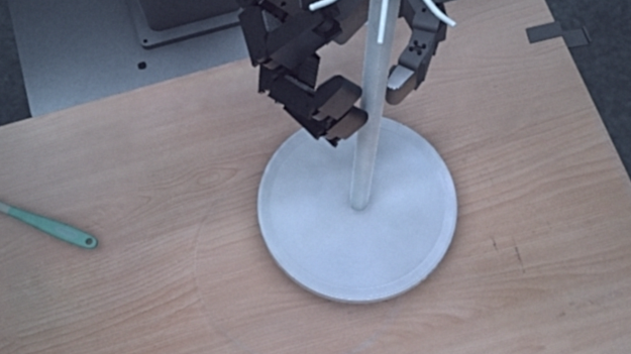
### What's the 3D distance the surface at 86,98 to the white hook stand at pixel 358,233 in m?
0.518 m

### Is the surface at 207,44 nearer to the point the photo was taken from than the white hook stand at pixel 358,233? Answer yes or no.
no

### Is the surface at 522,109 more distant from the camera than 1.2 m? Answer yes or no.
no

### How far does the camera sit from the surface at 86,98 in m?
1.159 m

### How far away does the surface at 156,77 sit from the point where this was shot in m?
1.168 m

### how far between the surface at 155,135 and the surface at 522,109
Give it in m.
0.409 m

